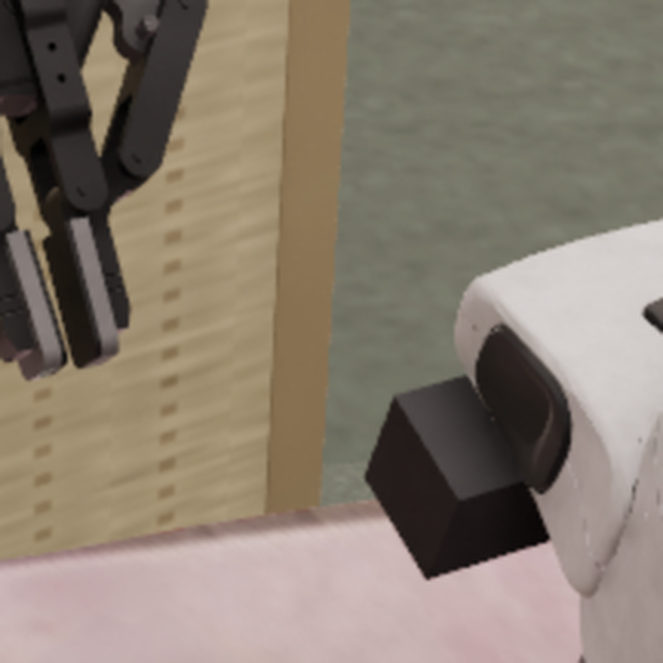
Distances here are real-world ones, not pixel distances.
Input: Let me check the distance from the point at (x=639, y=376) to the point at (x=161, y=498). Use a full sentence.
Output: A string stretched from the point at (x=639, y=376) to the point at (x=161, y=498) would measure 42.2 inches.
Input: How far back from the lens is the point at (x=182, y=262)? Use a full sentence.
Output: Judging by eye, the point at (x=182, y=262) is 59.8 inches from the camera.
Input: Give me the depth of the point at (x=639, y=376). Use a full sentence.
Output: Looking through the camera, the point at (x=639, y=376) is about 20.9 inches away.
Input: Now determine: the point at (x=32, y=170) or the point at (x=161, y=498), which is farther from the camera? Use a full sentence.
Output: Between the point at (x=161, y=498) and the point at (x=32, y=170), the one that lies farther from the camera is the point at (x=161, y=498).
